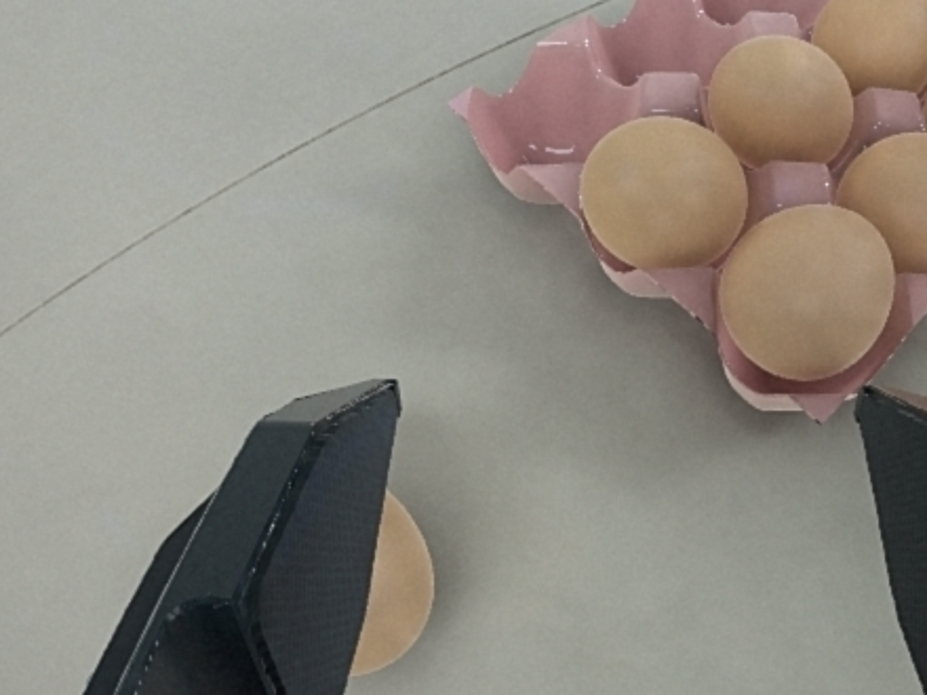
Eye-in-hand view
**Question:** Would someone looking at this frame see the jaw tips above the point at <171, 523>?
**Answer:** Yes.

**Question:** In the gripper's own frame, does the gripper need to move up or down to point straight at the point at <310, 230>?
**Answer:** Down.

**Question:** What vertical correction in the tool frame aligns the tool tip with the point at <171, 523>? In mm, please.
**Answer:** Down: 80 mm.

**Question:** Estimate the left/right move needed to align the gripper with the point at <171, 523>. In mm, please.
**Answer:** Left: 120 mm.

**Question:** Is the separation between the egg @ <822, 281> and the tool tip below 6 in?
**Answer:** Yes.

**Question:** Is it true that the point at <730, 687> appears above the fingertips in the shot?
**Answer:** No.

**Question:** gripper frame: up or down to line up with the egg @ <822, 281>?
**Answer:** Down.

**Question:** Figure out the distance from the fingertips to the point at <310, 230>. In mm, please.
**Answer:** Approx. 176 mm.

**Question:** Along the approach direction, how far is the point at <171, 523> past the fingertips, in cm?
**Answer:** Approx. 5.5 cm.

